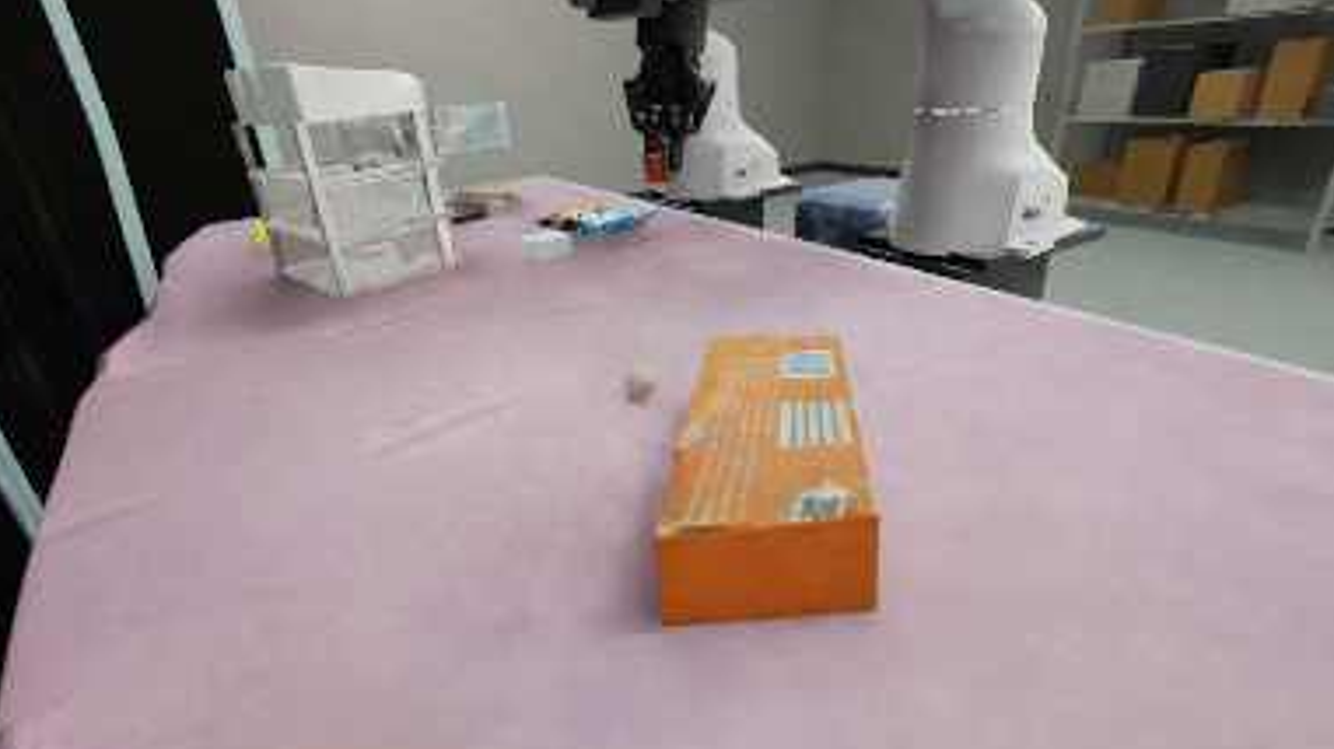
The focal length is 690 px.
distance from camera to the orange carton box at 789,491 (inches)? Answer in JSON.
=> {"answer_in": 11.2}
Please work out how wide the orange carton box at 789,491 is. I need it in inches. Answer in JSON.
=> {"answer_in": 3.4}
